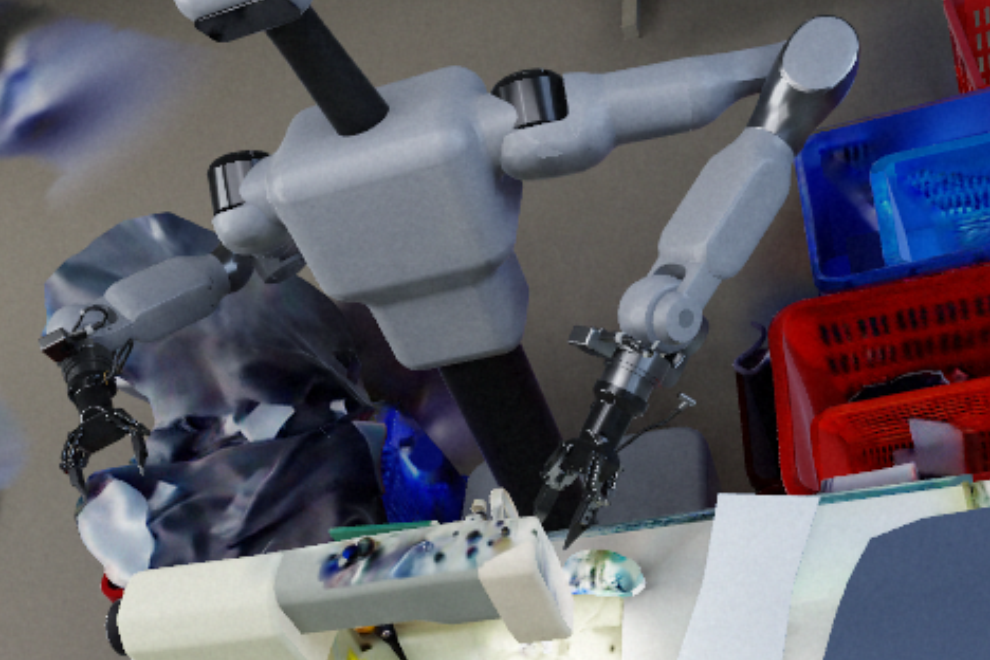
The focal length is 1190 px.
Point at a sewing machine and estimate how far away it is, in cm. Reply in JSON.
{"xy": [244, 637], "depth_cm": 135.2}
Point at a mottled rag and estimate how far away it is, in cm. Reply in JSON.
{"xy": [610, 567], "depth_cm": 143.8}
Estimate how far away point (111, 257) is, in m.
2.623
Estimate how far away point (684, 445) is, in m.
2.207
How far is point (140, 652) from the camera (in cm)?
140.4
